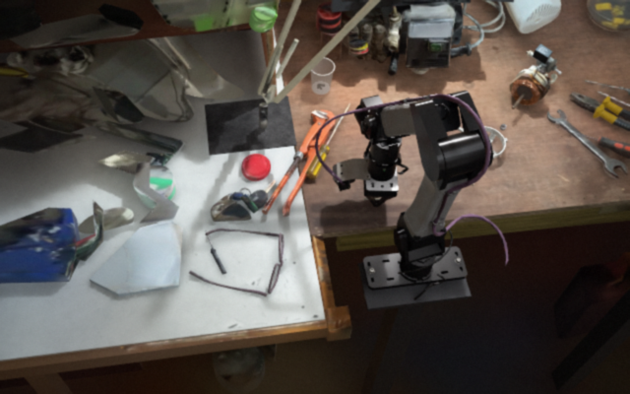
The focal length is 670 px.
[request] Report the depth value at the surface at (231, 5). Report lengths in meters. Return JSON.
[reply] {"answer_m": 1.37}
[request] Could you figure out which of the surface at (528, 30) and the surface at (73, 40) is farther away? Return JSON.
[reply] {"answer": "surface at (528, 30)"}
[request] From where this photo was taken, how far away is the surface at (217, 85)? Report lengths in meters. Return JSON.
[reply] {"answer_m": 1.64}
